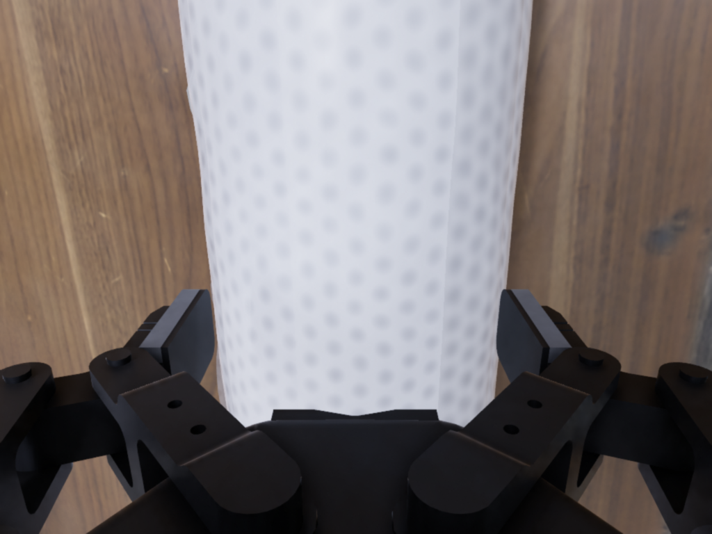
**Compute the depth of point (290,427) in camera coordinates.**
About 9.7 cm from the camera.

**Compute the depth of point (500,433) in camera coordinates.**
About 8.6 cm from the camera.

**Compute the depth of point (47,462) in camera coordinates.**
About 11.3 cm from the camera.

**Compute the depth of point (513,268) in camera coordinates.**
About 29.3 cm from the camera.

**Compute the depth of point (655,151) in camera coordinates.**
About 26.2 cm from the camera.

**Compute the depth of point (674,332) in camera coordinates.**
About 29.2 cm from the camera.

